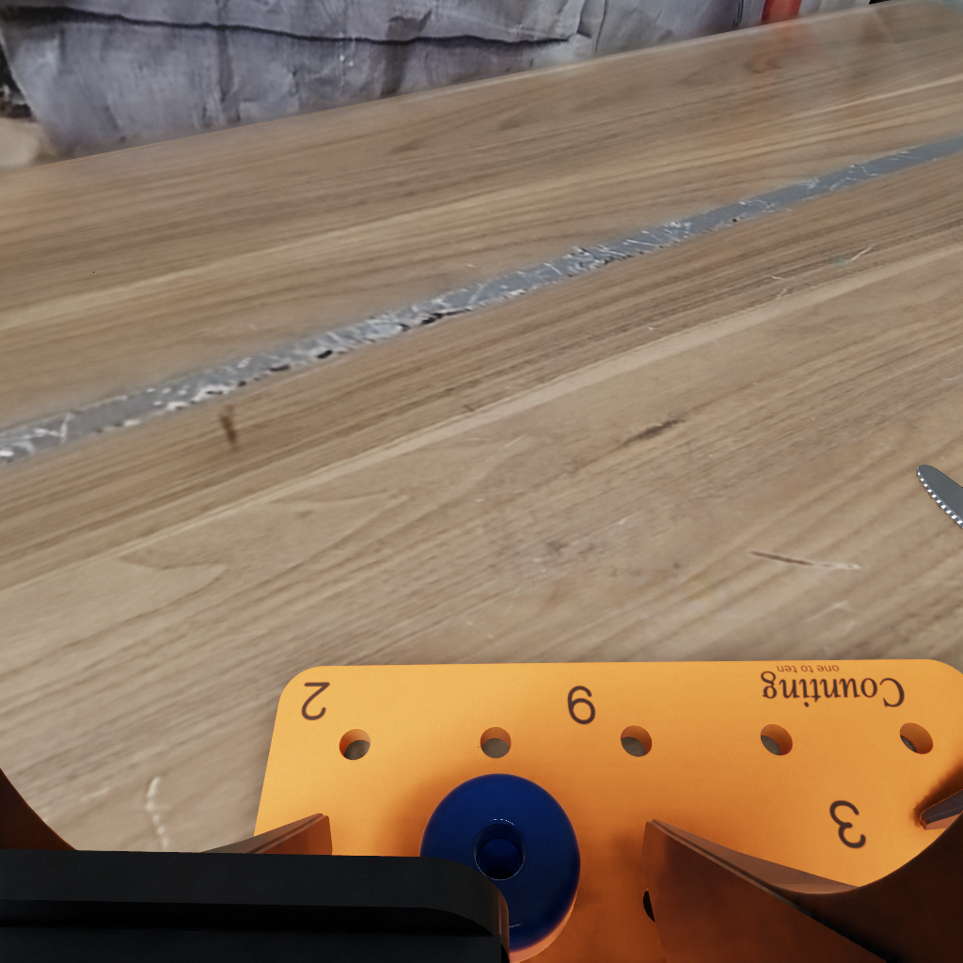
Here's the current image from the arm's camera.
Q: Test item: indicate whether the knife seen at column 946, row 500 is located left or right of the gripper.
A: right
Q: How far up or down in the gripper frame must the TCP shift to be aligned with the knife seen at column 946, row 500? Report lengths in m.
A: up by 0.019 meters
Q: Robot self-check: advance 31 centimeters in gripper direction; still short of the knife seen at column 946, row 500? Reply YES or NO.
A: NO
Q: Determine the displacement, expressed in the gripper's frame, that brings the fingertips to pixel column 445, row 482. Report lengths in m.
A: left by 0.018 meters, up by 0.022 meters, forward by 0.140 meters
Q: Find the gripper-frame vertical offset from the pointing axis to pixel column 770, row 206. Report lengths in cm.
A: up by 11.8 centimeters
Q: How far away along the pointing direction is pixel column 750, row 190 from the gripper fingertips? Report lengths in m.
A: 0.357 meters
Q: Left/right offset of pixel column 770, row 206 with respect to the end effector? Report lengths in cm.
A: right by 16.7 centimeters
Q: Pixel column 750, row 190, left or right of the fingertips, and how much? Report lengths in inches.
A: right by 6.3 inches
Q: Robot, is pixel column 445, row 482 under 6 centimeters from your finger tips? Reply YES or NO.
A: NO
